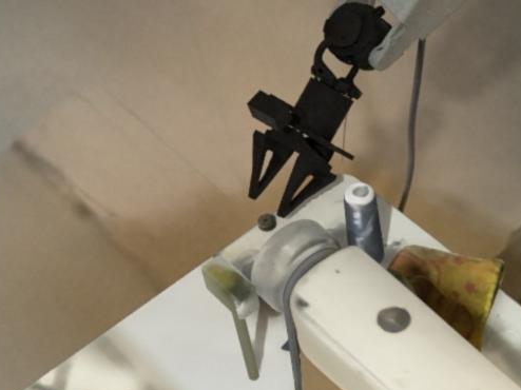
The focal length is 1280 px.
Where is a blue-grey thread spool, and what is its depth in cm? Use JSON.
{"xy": [354, 207], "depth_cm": 136.4}
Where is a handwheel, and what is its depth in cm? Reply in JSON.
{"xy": [298, 233], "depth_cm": 122.2}
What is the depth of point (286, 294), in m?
1.217
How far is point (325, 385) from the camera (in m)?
1.240
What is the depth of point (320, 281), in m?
1.170
